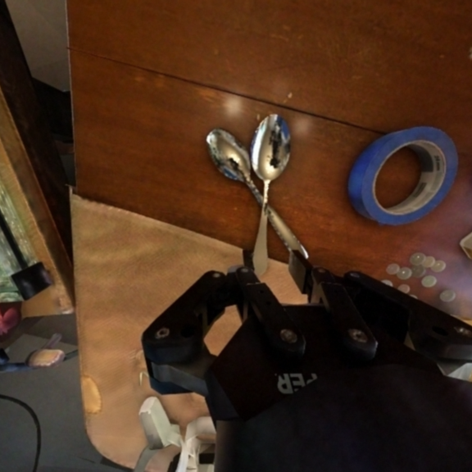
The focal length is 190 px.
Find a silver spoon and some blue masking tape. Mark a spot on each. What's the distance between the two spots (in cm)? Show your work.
Silver spoon: at (238, 166), depth: about 21.3 cm
Blue masking tape: at (437, 147), depth: about 20.1 cm
Difference in the image plane: about 21.5 cm
Depth difference = 21.3 - 20.1 = 1.2 cm
Distance = sqrt(difference in the image plane^2 + depth difference^2) = sqrt(21.5^2 + 1.2^2) = 21.5 cm
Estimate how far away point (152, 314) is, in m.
0.294
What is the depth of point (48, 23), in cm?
76.1
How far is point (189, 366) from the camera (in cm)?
6.9
